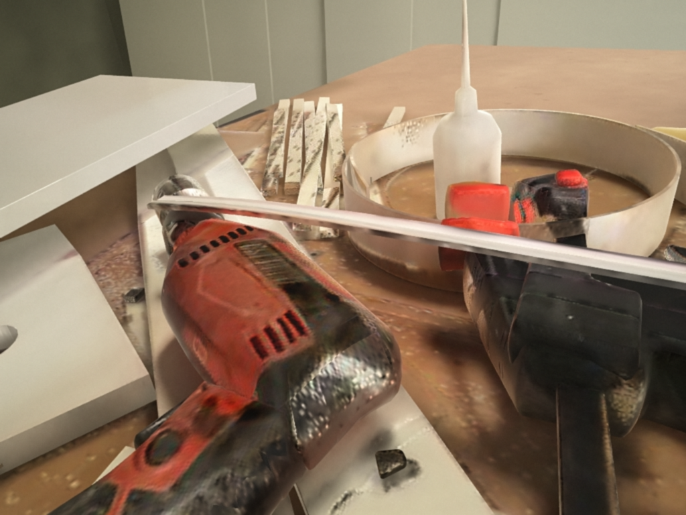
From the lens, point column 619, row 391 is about 21.3 cm away.
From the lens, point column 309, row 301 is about 21.7 cm away.
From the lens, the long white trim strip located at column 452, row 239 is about 23.6 cm away.
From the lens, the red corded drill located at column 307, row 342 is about 19.9 cm away.
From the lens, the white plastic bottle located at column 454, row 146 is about 36.9 cm away.
